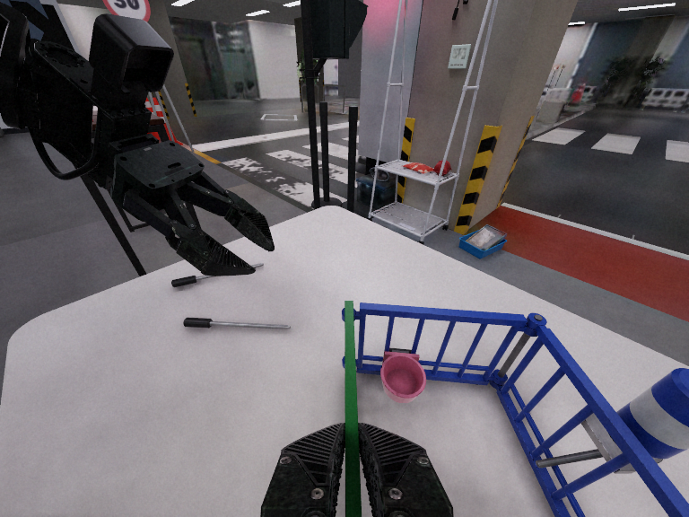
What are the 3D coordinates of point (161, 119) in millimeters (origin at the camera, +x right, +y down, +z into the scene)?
(-748, -565, 1052)

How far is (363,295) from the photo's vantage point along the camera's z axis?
0.41 m

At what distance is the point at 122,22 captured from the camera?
200 millimetres

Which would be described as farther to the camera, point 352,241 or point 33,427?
point 352,241

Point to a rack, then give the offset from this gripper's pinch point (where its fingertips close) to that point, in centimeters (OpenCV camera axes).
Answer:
(407, 226), offset (49.8, -36.5, 188.7)

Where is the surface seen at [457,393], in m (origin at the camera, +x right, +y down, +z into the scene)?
(0.125, 0.149, 0.285)

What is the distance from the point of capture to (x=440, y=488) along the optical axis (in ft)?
0.33

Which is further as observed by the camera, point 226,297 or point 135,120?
point 226,297

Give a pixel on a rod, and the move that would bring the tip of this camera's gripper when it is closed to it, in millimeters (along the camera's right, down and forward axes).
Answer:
[196, 321], offset (-204, -26, 186)

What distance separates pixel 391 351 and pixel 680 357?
72.08 inches

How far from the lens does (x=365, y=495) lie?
21.7 cm

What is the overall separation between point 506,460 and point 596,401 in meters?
0.11

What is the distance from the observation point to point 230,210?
32.7 centimetres

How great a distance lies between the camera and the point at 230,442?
0.812 ft

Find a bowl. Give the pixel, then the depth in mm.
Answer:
(404, 381), 263 mm

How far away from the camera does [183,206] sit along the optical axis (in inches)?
10.95

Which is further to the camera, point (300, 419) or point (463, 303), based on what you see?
point (463, 303)

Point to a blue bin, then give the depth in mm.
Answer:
(472, 249), 1862 mm

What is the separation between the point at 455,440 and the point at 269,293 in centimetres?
30.5

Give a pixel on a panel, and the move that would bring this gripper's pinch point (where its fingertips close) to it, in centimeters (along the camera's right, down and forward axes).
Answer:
(350, 352), offset (0.0, -4.0, 3.5)

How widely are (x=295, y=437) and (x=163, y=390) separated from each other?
0.527 ft

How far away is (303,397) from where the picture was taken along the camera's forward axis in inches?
11.10
